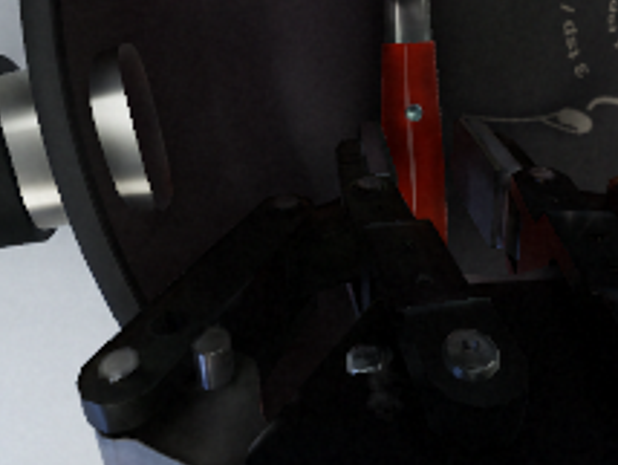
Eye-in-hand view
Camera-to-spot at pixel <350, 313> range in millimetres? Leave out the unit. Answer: 184
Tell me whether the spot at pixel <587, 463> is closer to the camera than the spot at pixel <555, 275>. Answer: Yes.
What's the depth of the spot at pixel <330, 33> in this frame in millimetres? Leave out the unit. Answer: 157
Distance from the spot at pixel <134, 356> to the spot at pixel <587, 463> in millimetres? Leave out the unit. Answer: 59
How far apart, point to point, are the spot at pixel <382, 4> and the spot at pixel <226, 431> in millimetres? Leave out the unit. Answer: 119
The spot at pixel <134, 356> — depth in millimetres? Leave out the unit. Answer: 87
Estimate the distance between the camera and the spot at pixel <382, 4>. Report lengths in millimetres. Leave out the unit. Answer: 154
